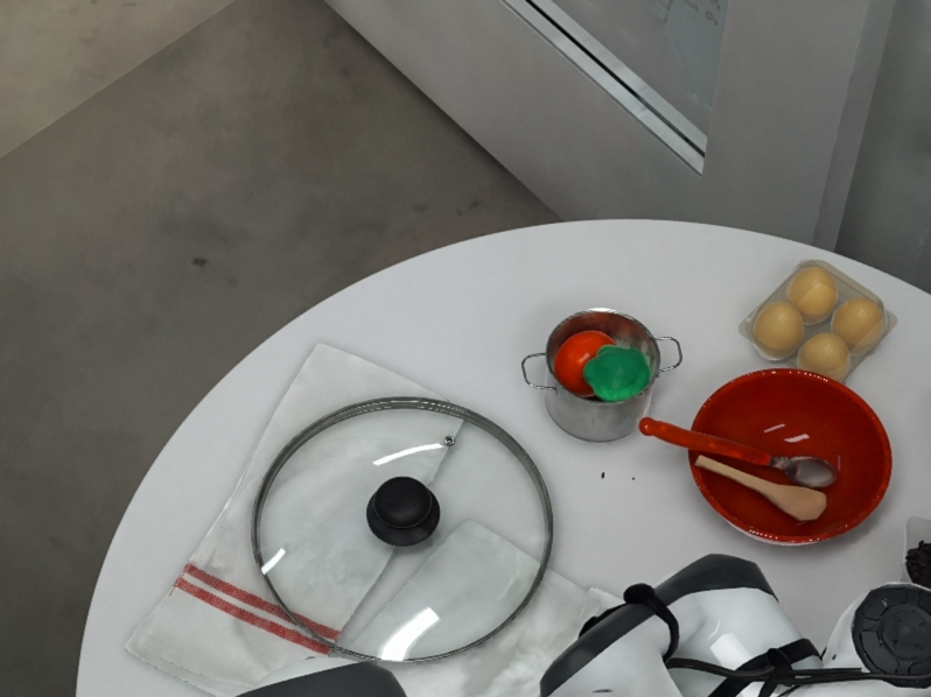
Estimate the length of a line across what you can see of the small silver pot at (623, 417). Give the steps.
True size: about 11.0 cm
Opposite edges: (558, 427), (631, 316)
Size in pixels = sqrt((631 - 558)^2 + (427 - 316)^2) = 133 px
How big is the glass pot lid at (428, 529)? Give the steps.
True size: about 24.5 cm
Opposite edges: (251, 529), (552, 529)
Size in pixels = 552 - 251 = 301 px
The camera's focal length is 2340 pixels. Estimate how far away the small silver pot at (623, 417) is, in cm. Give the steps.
Distance from the camera = focal length * true size / size in pixels = 2340 * 11.0 / 133 = 193.5 cm
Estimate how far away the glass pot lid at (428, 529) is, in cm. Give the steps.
Distance from the camera = focal length * true size / size in pixels = 2340 * 24.5 / 301 = 190.5 cm
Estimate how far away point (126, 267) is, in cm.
292.4
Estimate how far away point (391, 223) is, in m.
2.943
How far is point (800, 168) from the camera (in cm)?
241.2
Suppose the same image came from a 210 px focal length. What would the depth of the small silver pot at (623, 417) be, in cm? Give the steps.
Distance from the camera = focal length * true size / size in pixels = 210 * 11.0 / 133 = 17.4 cm
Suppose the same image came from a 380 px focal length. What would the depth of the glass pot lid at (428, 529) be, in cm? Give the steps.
Distance from the camera = focal length * true size / size in pixels = 380 * 24.5 / 301 = 30.9 cm
